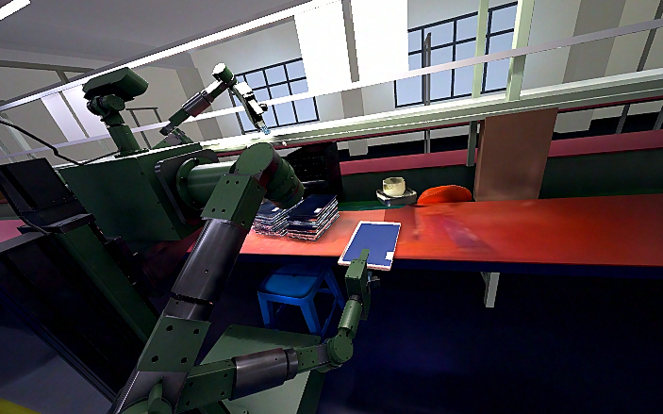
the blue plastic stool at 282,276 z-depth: 113.7 centimetres
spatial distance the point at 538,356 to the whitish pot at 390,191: 101.2 centimetres
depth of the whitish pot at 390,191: 112.6 centimetres
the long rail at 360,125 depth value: 102.5 centimetres
